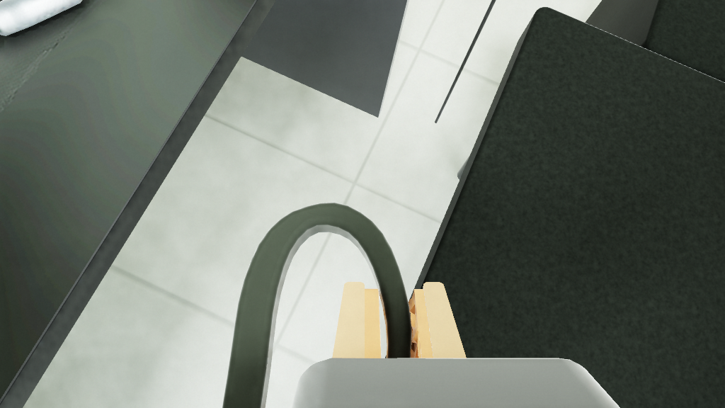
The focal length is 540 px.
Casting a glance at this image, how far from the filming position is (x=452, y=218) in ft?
1.808

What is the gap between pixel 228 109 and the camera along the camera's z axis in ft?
3.351

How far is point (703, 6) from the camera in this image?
0.663 m

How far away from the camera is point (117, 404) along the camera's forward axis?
849 millimetres

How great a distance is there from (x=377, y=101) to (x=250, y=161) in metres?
0.258

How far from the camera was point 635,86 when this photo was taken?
619 millimetres

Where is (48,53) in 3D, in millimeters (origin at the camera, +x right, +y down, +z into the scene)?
(-106, -51, 182)

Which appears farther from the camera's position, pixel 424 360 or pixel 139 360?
pixel 139 360

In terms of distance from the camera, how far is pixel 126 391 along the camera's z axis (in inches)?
33.69

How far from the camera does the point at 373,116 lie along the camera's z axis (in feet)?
3.422

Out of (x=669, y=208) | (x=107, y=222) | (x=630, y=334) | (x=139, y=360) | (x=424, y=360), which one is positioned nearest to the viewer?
(x=424, y=360)

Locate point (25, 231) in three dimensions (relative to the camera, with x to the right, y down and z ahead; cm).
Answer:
(-10.2, 0.8, 16.3)

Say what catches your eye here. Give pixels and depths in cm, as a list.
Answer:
- dark-handled scissors [287,241]: 11.8 cm

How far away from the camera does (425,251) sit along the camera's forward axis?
3.180 feet

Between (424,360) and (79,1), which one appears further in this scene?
(79,1)

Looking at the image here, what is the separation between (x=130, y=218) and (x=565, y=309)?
0.461 meters

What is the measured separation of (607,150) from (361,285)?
1.810 ft
